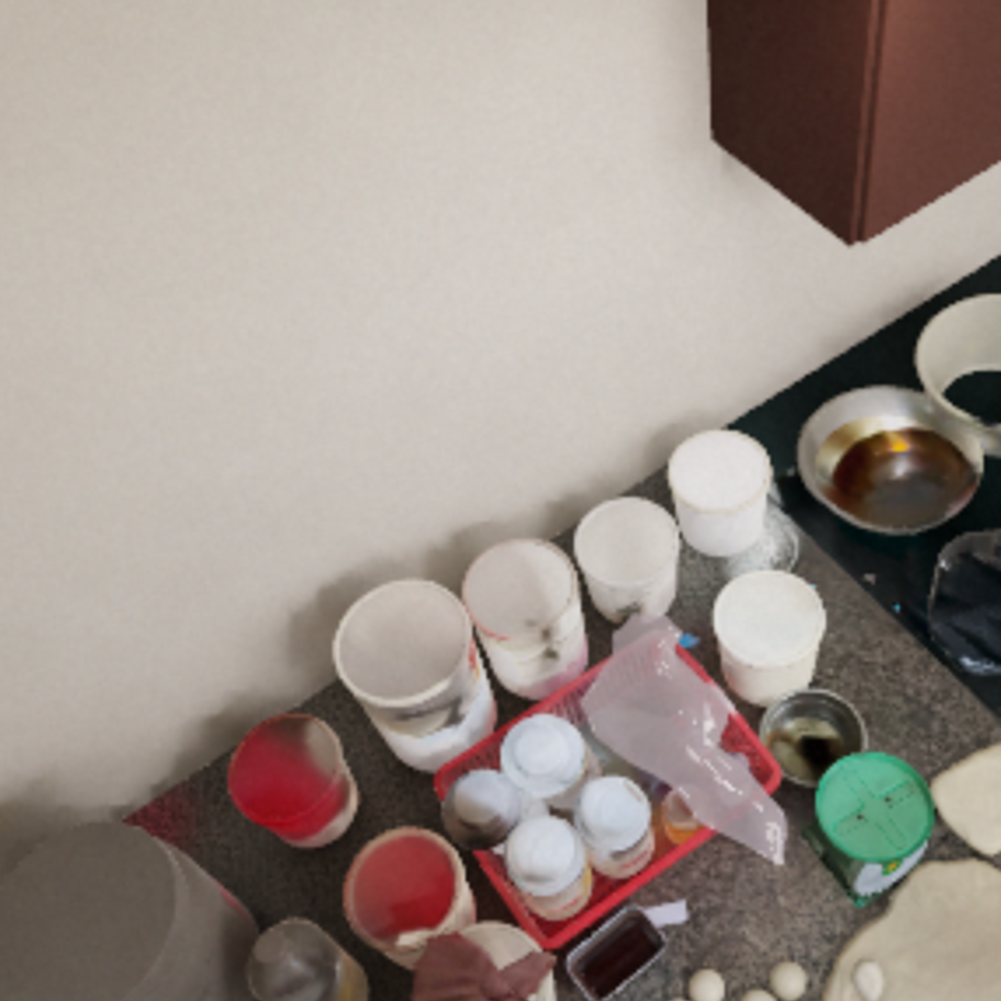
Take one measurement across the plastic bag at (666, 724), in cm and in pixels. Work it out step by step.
Physical size ≈ 39.7 cm
Opposite edges: (612, 648), (756, 853)
Size in the image = √((756 − 612)² + (853 − 648)²) = 251 px
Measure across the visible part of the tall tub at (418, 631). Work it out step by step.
Physical size ≈ 20.5 cm
Opposite edges: (364, 708), (472, 633)
Size in the image = √((472 − 364)² + (708 − 633)²) = 131 px
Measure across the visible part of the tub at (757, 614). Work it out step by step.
Physical size ≈ 16.6 cm
Opposite edges: (718, 638), (822, 638)
Size in the image = 822 − 718 = 104 px
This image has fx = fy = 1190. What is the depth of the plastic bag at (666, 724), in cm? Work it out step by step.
Distance = focal length × physical size ÷ size in the image = 1190 × 39.7 ÷ 251 = 188.2 cm
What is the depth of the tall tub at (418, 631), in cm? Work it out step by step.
Distance = focal length × physical size ÷ size in the image = 1190 × 20.5 ÷ 131 = 186.2 cm
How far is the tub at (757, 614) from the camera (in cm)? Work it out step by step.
Distance = focal length × physical size ÷ size in the image = 1190 × 16.6 ÷ 104 = 189.9 cm
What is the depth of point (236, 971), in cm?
179.1
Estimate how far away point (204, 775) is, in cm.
211.6
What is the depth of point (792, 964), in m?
1.777
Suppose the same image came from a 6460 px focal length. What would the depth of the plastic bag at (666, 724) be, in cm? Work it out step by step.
Distance = focal length × physical size ÷ size in the image = 6460 × 39.7 ÷ 251 = 1021.8 cm
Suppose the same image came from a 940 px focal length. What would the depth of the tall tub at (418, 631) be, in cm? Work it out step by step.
Distance = focal length × physical size ÷ size in the image = 940 × 20.5 ÷ 131 = 147.1 cm
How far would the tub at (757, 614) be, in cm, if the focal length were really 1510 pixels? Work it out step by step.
Distance = focal length × physical size ÷ size in the image = 1510 × 16.6 ÷ 104 = 241.0 cm
